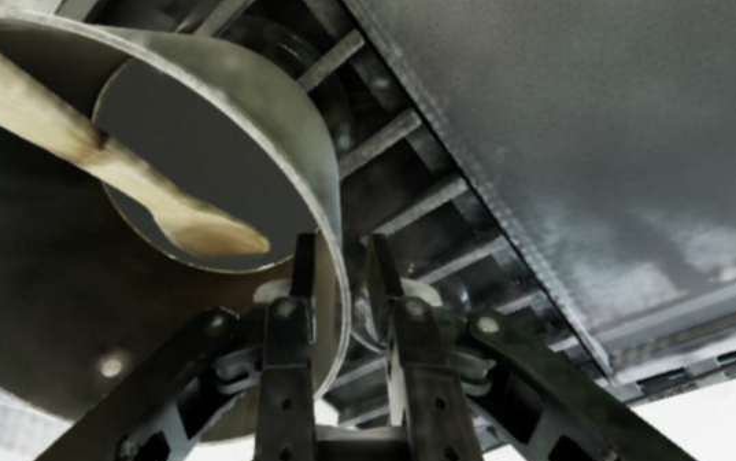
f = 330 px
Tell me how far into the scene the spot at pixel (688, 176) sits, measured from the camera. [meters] 0.245 meters
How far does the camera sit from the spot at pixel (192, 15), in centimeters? 21.0 centimeters
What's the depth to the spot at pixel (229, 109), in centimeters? 7.5 centimeters
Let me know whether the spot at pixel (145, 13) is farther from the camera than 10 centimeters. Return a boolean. true
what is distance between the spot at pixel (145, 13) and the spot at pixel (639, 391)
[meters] 0.515 meters
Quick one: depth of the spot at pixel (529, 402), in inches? 3.9 inches
